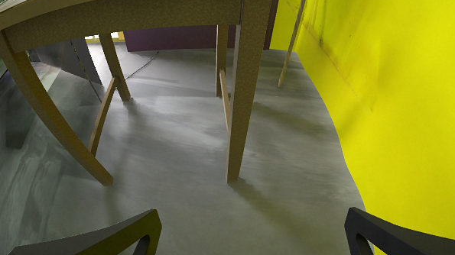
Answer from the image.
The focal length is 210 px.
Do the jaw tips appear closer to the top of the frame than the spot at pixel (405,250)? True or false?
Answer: True.
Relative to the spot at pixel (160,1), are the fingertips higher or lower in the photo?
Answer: Lower.
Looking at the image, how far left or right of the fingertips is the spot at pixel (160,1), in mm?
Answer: Left 142 mm.
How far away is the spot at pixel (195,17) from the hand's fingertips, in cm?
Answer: 30.9 cm.
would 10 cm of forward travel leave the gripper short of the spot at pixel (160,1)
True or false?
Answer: True.
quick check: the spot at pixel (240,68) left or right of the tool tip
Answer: Left.
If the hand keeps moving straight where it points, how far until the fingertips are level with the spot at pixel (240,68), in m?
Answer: 0.323 m.
